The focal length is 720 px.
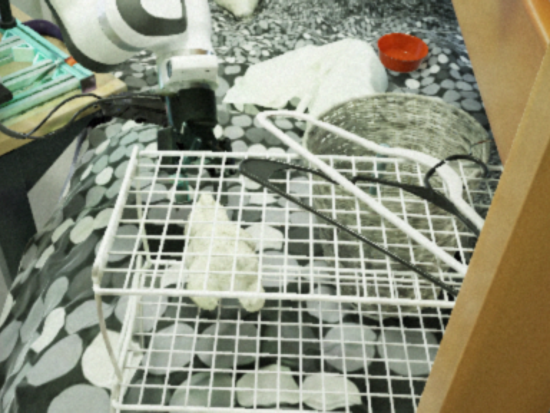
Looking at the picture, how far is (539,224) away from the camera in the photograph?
37.5 cm

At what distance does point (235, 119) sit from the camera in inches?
59.05

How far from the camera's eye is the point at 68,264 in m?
1.278

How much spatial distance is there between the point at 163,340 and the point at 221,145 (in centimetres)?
31.1

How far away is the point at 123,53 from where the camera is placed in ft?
3.317

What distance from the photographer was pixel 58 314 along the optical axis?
1.161 meters

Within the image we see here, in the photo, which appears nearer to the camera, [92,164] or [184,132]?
[184,132]

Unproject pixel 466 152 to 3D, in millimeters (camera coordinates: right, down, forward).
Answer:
(300, -84, 1130)

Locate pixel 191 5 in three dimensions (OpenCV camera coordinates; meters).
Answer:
(-0.120, -0.289, 1.028)

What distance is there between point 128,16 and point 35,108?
2.025 feet

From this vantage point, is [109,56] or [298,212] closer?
[109,56]

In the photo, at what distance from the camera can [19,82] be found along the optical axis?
151.3cm

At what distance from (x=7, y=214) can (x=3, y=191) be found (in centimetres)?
6.4

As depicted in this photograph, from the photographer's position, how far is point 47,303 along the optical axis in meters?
1.243

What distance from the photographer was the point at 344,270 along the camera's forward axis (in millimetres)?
1028

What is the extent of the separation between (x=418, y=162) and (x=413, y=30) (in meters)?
1.016

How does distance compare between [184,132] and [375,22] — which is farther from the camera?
[375,22]
